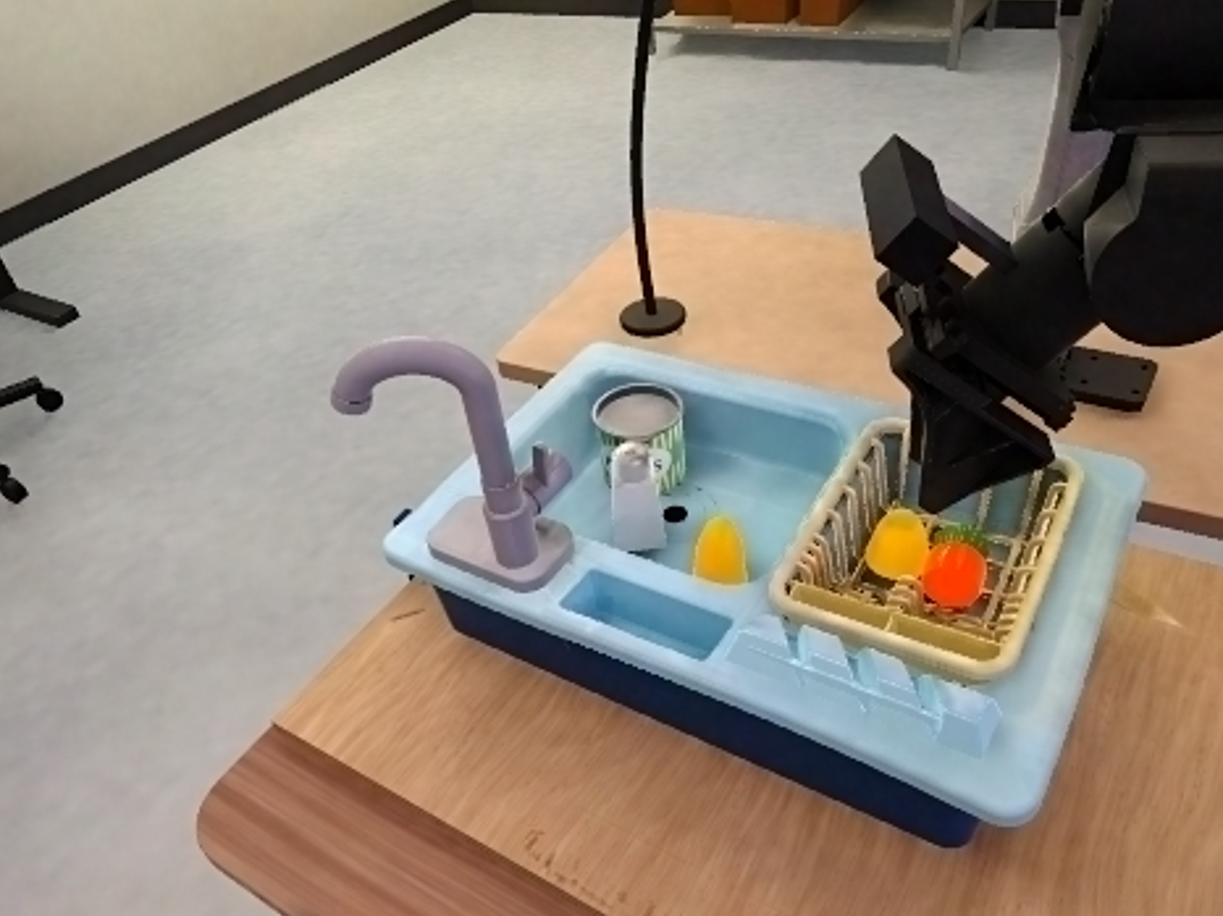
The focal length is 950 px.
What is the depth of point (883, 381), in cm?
88.7
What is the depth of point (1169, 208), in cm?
34.8
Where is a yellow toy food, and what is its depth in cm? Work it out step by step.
Position in the image: (883, 552)
Opposite edges: (886, 576), (917, 514)
Span in the image = sqrt((917 - 886)^2 + (576 - 514)^2) = 69 px
Actual span ≈ 4.3 cm
Depth = focal length * actual span / span in the image = 950 * 4.3 / 69 = 59.2 cm
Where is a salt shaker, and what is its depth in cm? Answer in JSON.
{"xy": [631, 465], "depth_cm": 60.7}
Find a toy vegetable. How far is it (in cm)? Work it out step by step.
Position in the image: (951, 586)
Opposite edges: (945, 606), (966, 525)
Span in the image = sqrt((966 - 945)^2 + (606 - 525)^2) = 84 px
Actual span ≈ 5.0 cm
Depth = focal length * actual span / span in the image = 950 * 5.0 / 84 = 56.5 cm
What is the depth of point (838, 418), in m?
0.644
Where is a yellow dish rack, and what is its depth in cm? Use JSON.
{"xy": [946, 641], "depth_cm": 49.8}
